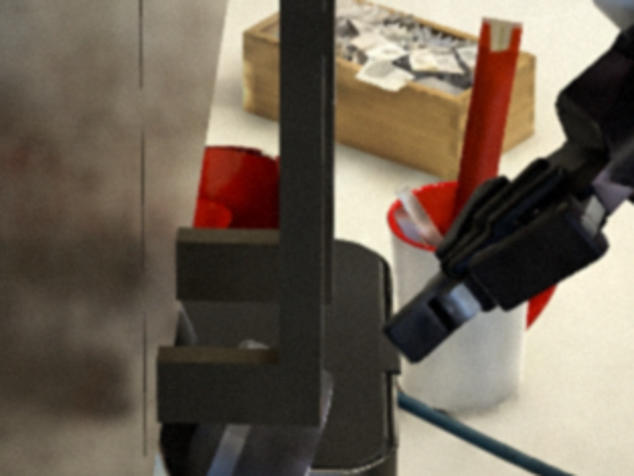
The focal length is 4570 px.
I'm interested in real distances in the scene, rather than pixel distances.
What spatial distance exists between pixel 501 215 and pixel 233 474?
7.35 inches

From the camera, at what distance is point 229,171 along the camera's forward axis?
279.8cm

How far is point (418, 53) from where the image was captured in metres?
3.002

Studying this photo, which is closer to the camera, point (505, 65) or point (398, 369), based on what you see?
point (398, 369)

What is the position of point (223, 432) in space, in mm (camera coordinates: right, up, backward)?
(-39, -82, -1918)

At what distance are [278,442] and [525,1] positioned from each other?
1.347 metres

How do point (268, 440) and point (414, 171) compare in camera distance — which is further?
point (414, 171)

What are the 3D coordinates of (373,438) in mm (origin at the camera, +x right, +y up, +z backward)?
(28, -100, -2273)

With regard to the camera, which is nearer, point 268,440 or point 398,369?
point 268,440

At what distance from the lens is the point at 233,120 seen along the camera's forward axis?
3065 millimetres

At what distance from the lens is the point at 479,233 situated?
203.0 cm

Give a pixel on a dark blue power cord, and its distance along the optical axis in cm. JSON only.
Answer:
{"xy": [539, 468], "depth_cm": 254.2}

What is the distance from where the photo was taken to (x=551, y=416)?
2.723 m

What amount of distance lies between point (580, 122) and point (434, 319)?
111 millimetres

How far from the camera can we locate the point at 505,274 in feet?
6.541

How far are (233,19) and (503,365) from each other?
22.19 inches

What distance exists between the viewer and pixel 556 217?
1.973m

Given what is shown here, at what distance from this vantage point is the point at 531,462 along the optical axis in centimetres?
254.2
